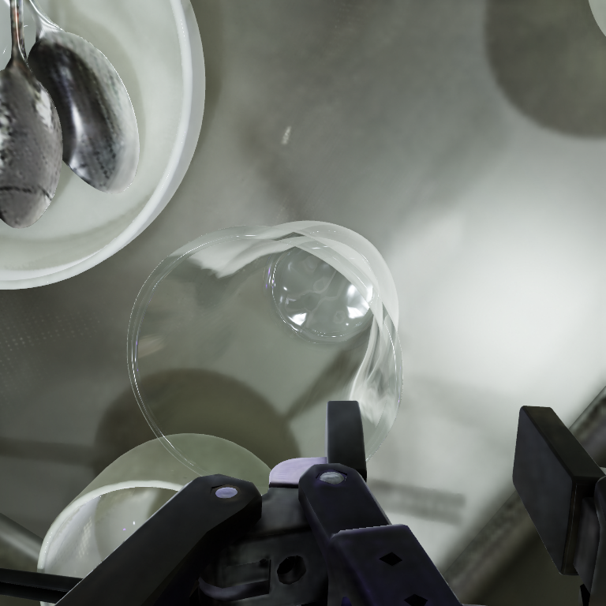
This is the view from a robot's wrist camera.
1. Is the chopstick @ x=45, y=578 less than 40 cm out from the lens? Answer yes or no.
Yes.
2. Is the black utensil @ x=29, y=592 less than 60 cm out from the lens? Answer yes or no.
Yes.
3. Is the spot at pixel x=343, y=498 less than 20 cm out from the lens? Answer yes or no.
Yes.
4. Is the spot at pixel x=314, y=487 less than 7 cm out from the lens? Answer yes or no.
No.
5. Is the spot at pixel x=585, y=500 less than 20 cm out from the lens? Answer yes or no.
Yes.
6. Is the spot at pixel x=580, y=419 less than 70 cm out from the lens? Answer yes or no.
Yes.
